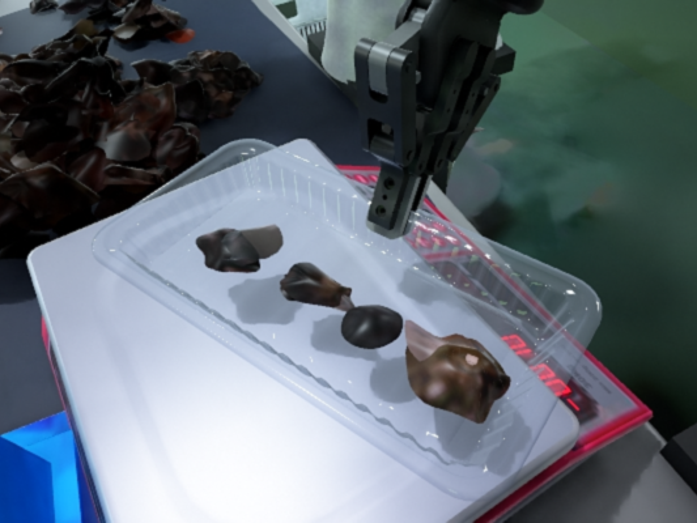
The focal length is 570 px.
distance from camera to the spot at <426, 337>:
10.7 inches.
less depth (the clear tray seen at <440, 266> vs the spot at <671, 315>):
The clear tray seen at <440, 266>.
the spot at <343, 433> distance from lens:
11.5 inches.
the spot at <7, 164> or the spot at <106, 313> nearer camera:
The spot at <106, 313>.
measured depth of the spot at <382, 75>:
9.5 inches.
